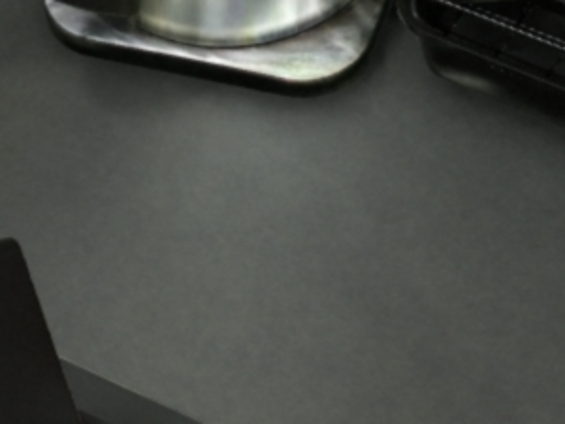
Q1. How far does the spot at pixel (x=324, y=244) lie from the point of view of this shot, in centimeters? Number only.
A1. 176

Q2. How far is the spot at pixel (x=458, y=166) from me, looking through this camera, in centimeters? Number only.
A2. 178

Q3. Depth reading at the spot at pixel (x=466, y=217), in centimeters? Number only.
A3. 176

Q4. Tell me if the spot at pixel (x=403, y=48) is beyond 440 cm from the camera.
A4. No.

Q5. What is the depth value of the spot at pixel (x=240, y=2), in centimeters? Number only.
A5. 179

